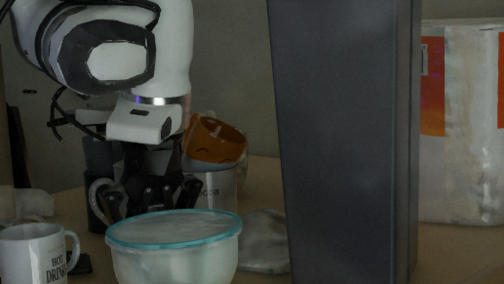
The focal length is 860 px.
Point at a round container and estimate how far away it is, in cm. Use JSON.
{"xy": [151, 273], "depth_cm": 94.1}
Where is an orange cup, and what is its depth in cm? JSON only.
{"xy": [209, 138], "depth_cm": 128.6}
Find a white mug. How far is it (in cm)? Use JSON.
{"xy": [37, 279], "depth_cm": 98.7}
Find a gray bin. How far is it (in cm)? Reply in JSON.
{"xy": [322, 55], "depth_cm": 88.2}
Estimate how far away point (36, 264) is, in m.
0.983
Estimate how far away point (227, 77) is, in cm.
194.3
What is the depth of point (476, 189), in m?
1.247
